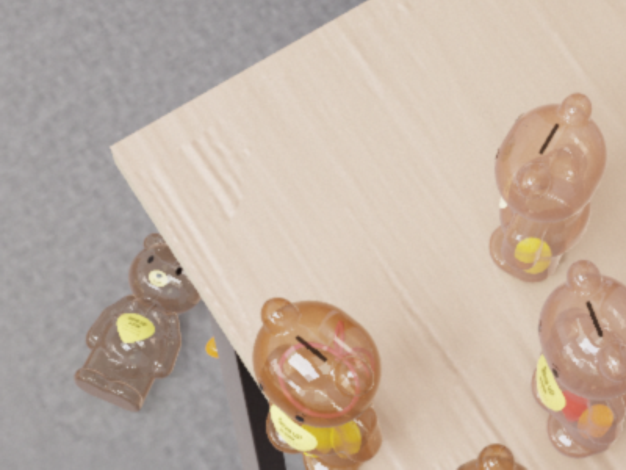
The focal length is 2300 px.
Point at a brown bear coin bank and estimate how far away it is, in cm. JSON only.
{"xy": [548, 148], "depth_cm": 151.5}
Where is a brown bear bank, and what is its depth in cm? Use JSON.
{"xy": [133, 345], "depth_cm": 233.1}
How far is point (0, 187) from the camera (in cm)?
248.2
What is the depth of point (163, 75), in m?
2.552
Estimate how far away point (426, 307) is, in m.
1.641
